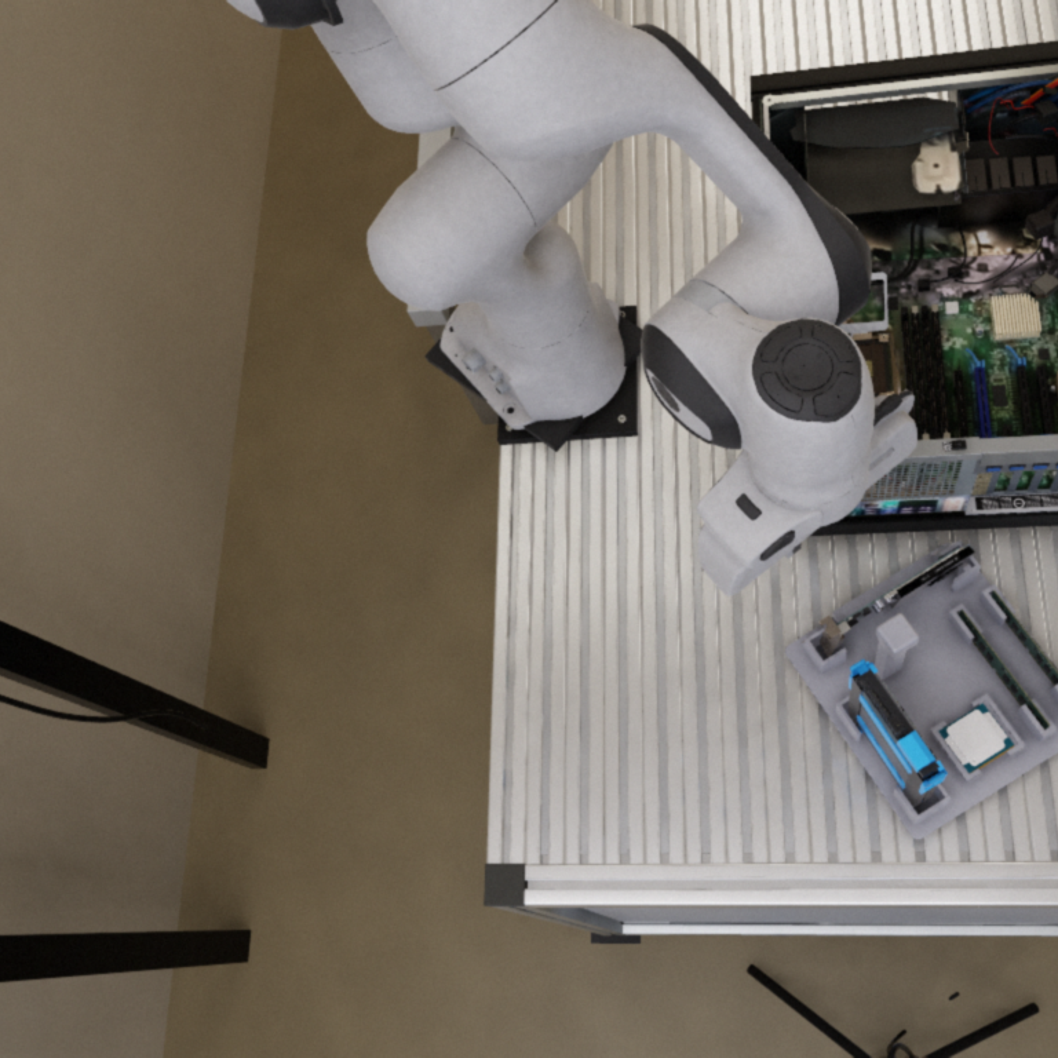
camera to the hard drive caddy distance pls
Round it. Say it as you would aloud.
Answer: one hundred four centimetres
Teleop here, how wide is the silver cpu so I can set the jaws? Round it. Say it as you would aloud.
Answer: five centimetres
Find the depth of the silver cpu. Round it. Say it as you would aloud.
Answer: one hundred fifteen centimetres
